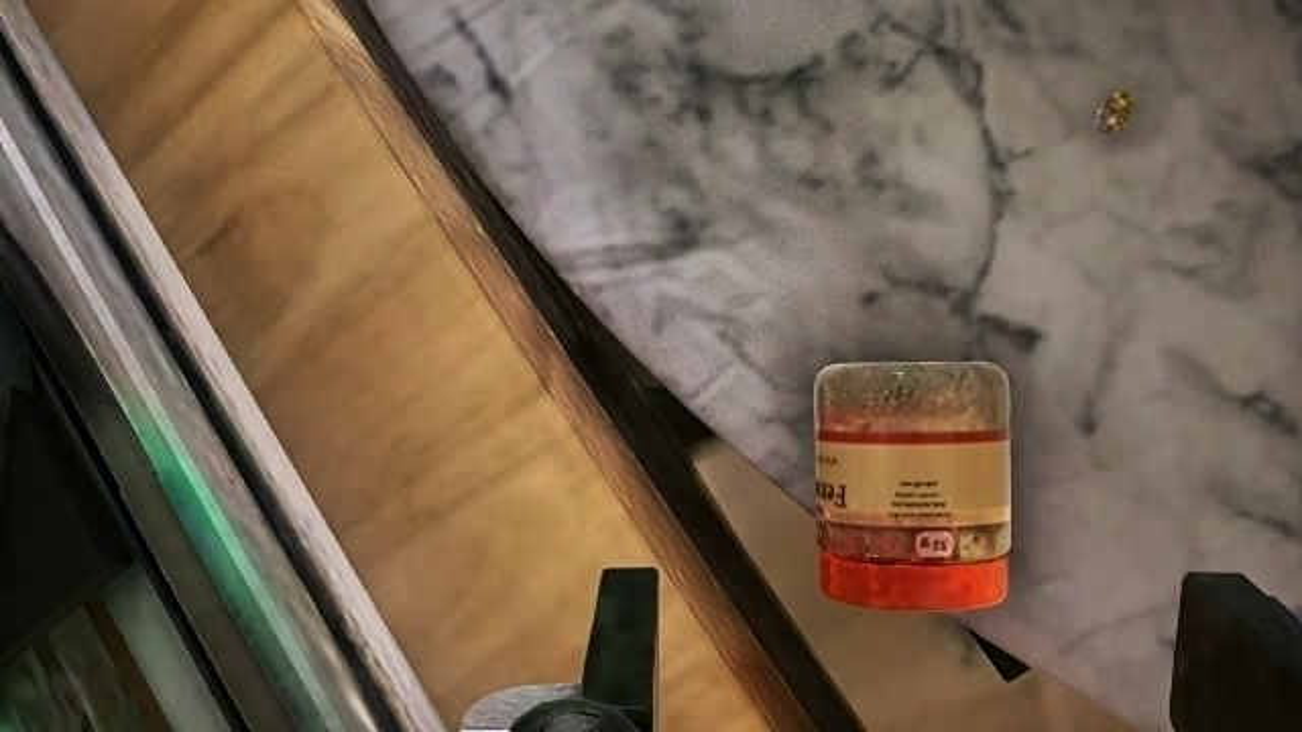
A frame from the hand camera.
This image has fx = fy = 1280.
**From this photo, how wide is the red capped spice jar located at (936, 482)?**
4.4cm.

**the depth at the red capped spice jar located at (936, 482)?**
27.9cm.

